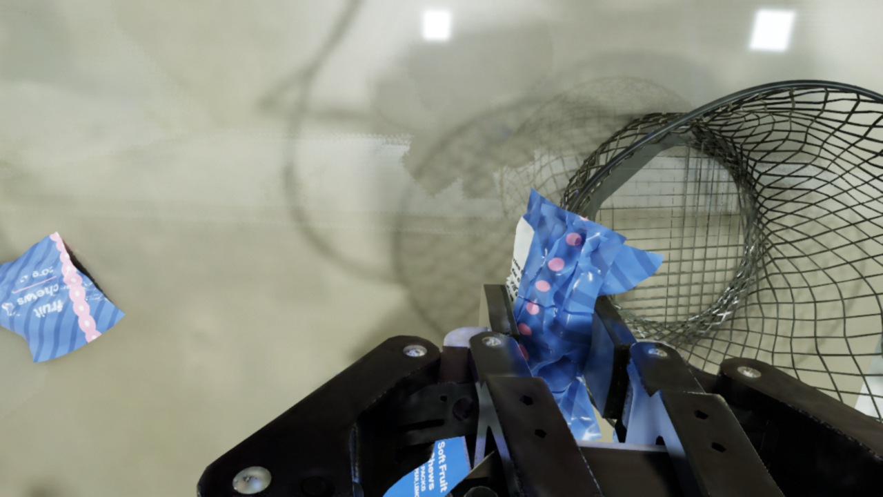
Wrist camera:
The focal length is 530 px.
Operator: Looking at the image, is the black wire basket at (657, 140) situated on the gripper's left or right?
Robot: Right
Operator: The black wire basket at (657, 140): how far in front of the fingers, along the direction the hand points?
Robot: About 66 mm
